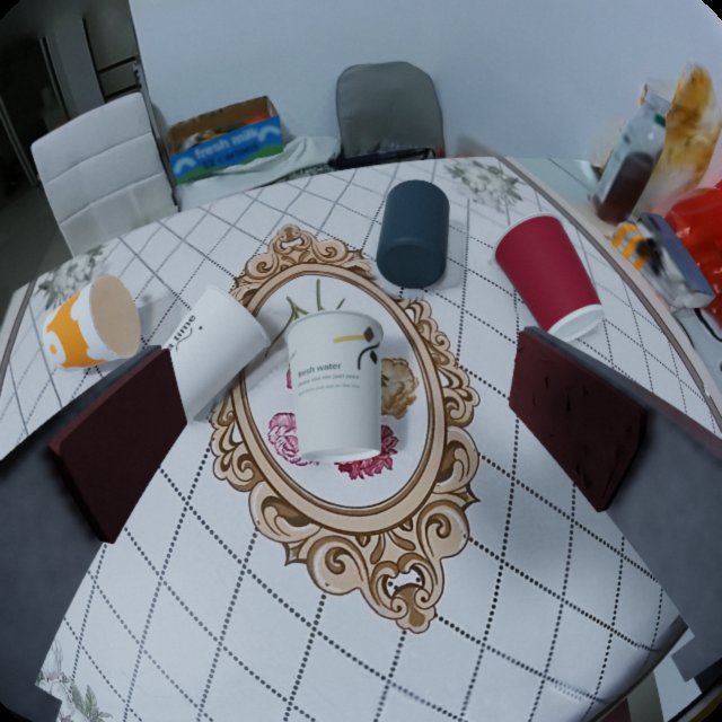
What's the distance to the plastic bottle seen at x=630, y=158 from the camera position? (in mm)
about 335 millimetres
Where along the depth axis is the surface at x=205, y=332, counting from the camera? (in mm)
about 223 millimetres
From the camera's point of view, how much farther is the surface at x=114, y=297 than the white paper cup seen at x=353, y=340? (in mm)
about 62 millimetres
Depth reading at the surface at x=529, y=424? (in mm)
about 74 millimetres
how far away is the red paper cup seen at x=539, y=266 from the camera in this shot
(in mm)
about 269 millimetres
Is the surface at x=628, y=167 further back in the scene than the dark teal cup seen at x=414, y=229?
yes
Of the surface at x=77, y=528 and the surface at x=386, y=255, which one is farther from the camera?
the surface at x=386, y=255
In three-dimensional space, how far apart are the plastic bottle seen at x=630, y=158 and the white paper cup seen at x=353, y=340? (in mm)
about 514 millimetres
